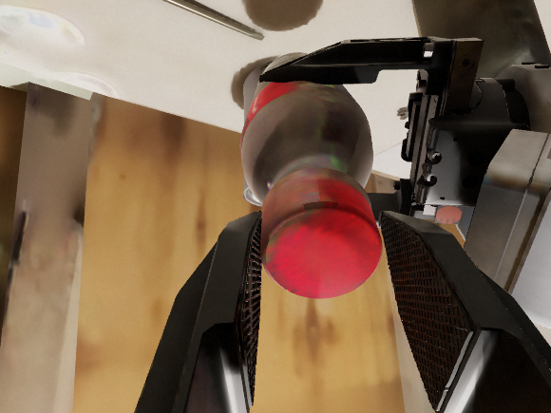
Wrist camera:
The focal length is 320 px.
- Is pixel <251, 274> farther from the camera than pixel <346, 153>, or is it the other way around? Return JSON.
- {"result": "pixel <346, 153>"}
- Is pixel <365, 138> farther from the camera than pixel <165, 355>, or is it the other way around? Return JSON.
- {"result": "pixel <365, 138>"}
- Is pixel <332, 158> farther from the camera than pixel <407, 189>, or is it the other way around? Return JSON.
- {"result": "pixel <407, 189>"}
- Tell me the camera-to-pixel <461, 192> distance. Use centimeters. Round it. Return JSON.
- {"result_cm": 13}
